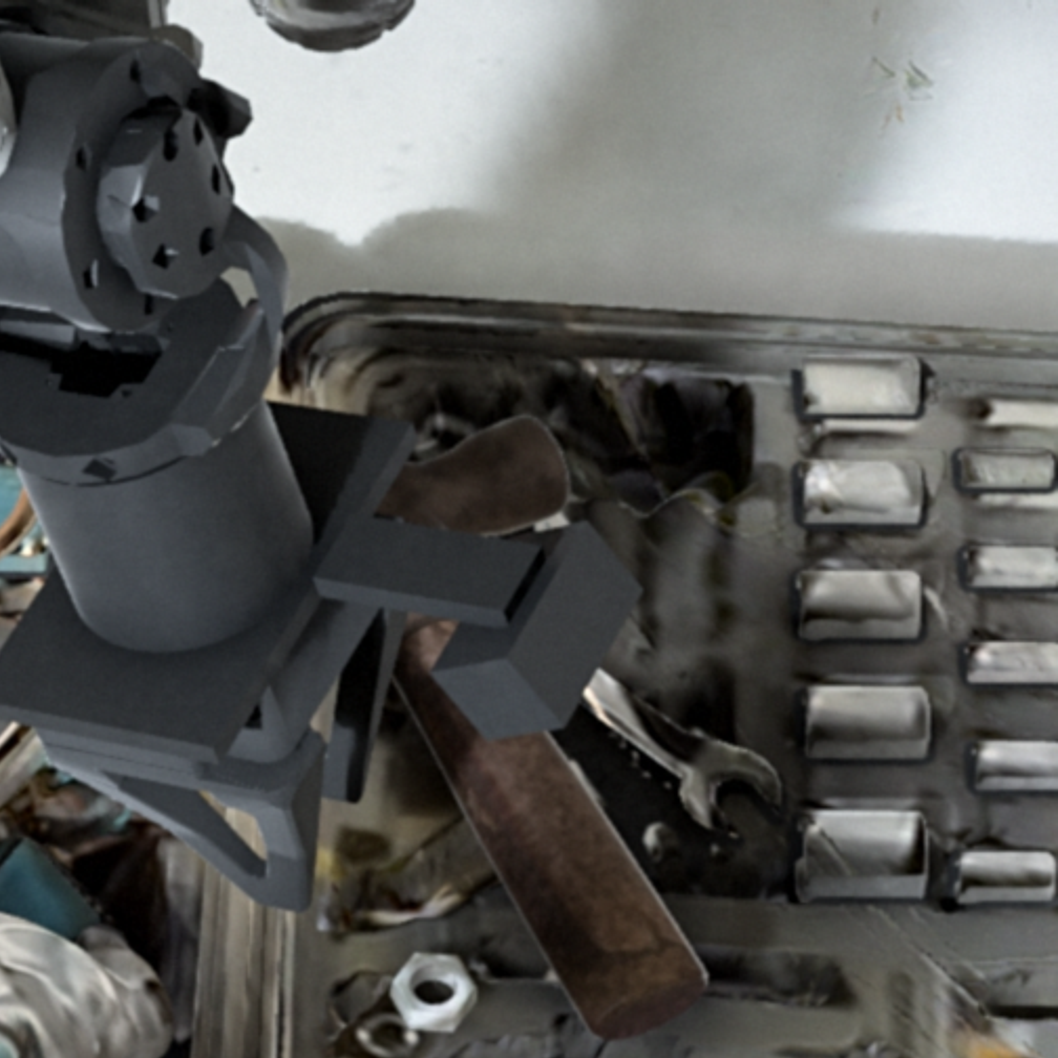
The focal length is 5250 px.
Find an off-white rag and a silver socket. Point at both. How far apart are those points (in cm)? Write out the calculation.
Off-white rag: at (59, 1014), depth ~ 124.8 cm
Silver socket: at (897, 492), depth ~ 138.2 cm
Difference across the image ~ 25.3 cm
Depth difference = 138.2 - 124.8 = 13.4 cm
Straight-line distance = sqrt(difference across the image**2 + depth difference**2) = sqrt(25.3**2 + 13.4**2) = 28.6 cm
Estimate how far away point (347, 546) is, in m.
1.162
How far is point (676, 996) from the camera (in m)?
1.278
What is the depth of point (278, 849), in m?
1.221
